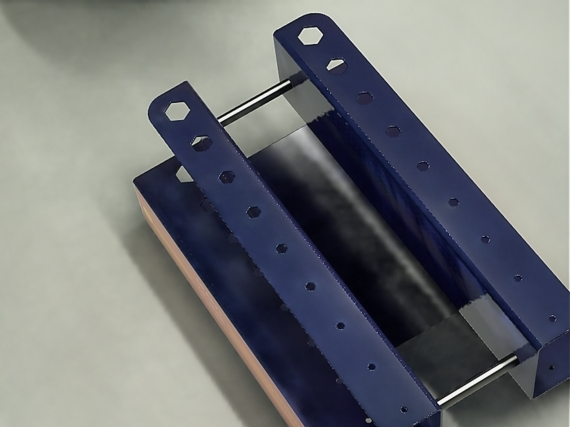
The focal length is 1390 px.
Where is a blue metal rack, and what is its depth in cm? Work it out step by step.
Position in the image: (400, 217)
Endpoints: (227, 337), (465, 172)
Span in pixels = √((465 − 227)² + (337 − 172)²) = 290 px
Physical span ≈ 12.5 cm
Depth = focal length × physical span ÷ span in pixels = 1390 × 12.5 ÷ 290 = 59.9 cm
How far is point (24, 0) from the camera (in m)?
0.753
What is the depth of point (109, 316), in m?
0.650
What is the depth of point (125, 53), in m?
0.725
